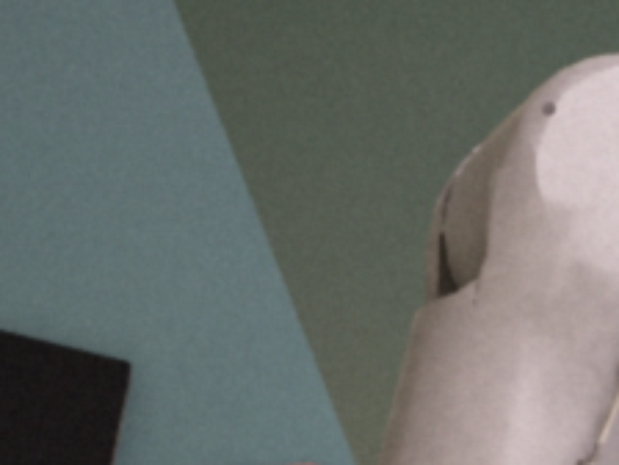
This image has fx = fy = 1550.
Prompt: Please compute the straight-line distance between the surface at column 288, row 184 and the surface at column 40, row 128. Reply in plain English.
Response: The distance from the surface at column 288, row 184 to the surface at column 40, row 128 is 1.04 m.

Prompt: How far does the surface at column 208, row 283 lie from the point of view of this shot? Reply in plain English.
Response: Measured from the camera, the surface at column 208, row 283 is 1.28 m away.

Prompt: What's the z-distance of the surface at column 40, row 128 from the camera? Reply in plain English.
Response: Judging by eye, the surface at column 40, row 128 is 1.38 m from the camera.

